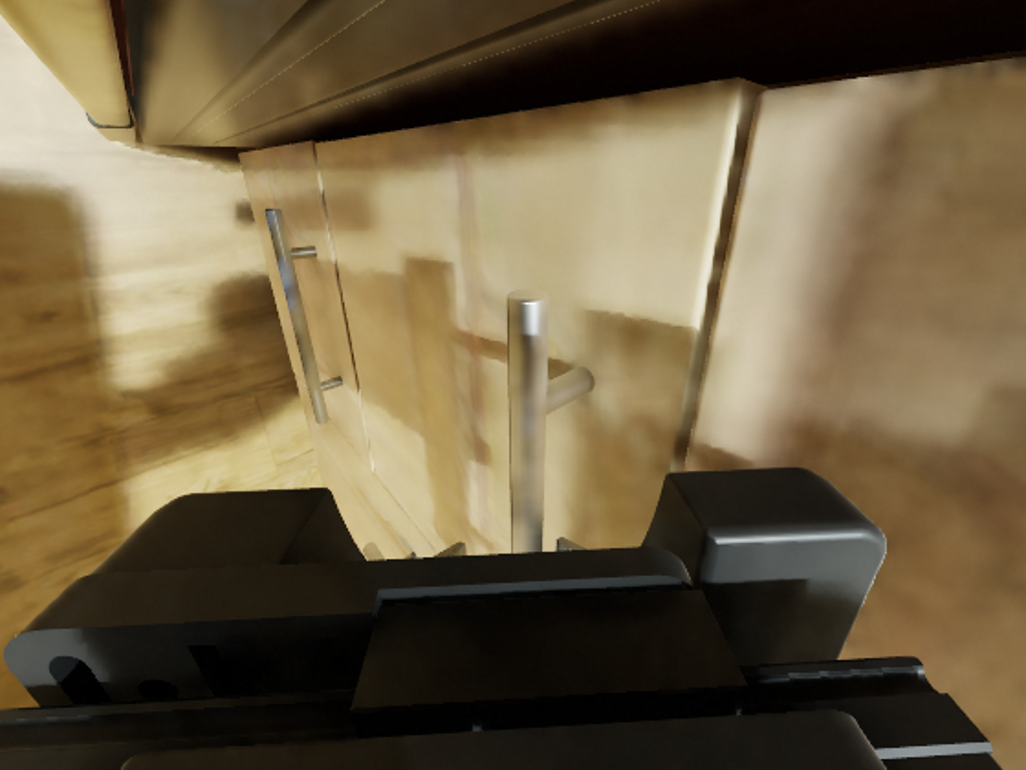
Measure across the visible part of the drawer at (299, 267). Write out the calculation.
Physical size ≈ 25.4 cm
Edge pixels: (280, 146), (324, 423)
Size in pixels = √((324 − 280)² + (423 − 146)²) = 280 px
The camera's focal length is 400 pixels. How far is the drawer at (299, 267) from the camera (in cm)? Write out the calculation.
Distance = focal length × physical size / size in pixels = 400 × 25.4 / 280 = 36.3 cm
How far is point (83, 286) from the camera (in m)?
0.520
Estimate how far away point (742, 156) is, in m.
0.094
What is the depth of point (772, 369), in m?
0.094
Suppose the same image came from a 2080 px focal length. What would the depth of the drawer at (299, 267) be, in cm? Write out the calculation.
Distance = focal length × physical size / size in pixels = 2080 × 25.4 / 280 = 188.7 cm
